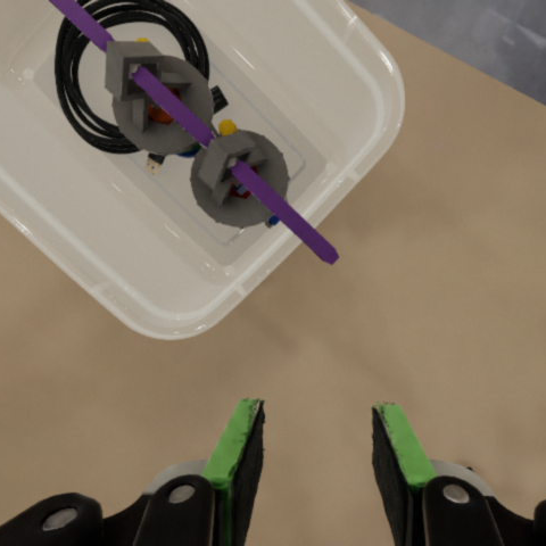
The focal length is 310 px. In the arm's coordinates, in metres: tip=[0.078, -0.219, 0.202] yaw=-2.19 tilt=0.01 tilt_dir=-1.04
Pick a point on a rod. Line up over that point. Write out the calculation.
Rod: at (311, 242)
Going straight down, the gripper lands at: (316, 321)
Offset right in the image ≈ -0.002 m
Offset up in the image ≈ 0.067 m
Image right, in the arm's axes = (cos(yaw), sin(yaw)) = (cos(-2.19), sin(-2.19)) = (-0.580, -0.814)
Image up, in the arm's axes = (-sin(yaw), cos(yaw)) = (0.814, -0.580)
Move = offset right · image right + offset up · image up = -0.002 · (-0.580, -0.814) + 0.067 · (0.814, -0.580) = (0.056, -0.037) m
Goal = tip + move = (0.078, -0.219) + (0.056, -0.037) = (0.134, -0.256) m
Distance to move = √(0.056² + (-0.037)²) = 0.067 m
Lined up before the move (within 0.02 m)? 0.067 ≥ 0.02, so no
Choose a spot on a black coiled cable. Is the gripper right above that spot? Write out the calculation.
Black coiled cable: at (118, 141)
Going straight down, the gripper lands at: (316, 321)
Offset right in the image ≈ -0.169 m
Offset up in the image ≈ 0.160 m
Image right, in the arm's axes = (cos(yaw), sin(yaw)) = (cos(-2.19), sin(-2.19)) = (-0.580, -0.814)
Image up, in the arm's axes = (-sin(yaw), cos(yaw)) = (0.814, -0.580)
Move = offset right · image right + offset up · image up = -0.169 · (-0.580, -0.814) + 0.160 · (0.814, -0.580) = (0.228, 0.045) m
Goal = tip + move = (0.078, -0.219) + (0.228, 0.045) = (0.306, -0.174) m
Distance to move = √(0.228² + 0.045²) = 0.232 m
Lined up (within 0.02 m)? 0.232 ≥ 0.02, so no
